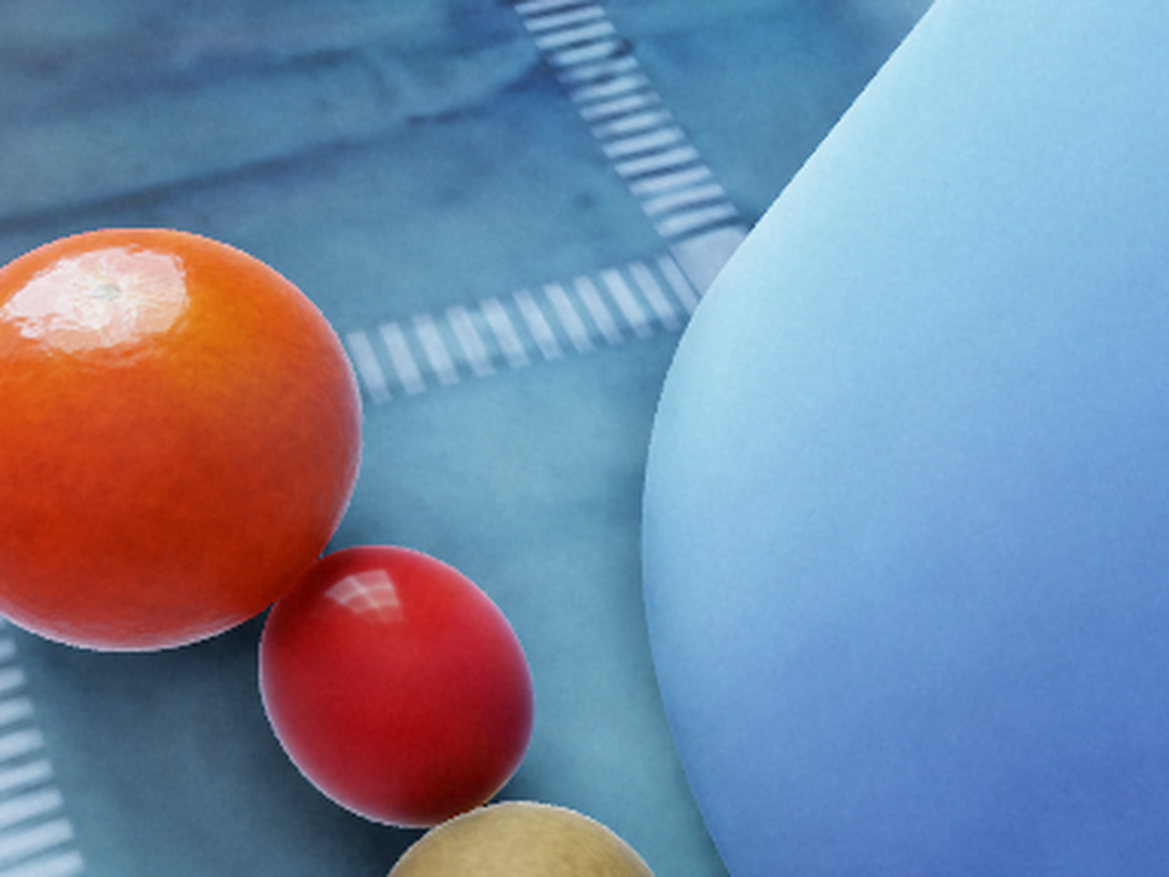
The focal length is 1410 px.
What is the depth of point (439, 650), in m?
0.13
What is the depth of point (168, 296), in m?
0.13
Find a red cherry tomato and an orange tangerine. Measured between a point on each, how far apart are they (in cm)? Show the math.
Red cherry tomato: at (458, 711), depth ≈ 12.5 cm
Orange tangerine: at (187, 443), depth ≈ 12.0 cm
Offset in the image plane ≈ 3.3 cm
Depth offset = 12.5 − 12.0 = 0.5 cm
Straight-line distance = √(offset in the image plane² + depth offset²) = √(3.3² + 0.5²) = 3.3 cm
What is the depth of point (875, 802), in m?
0.12
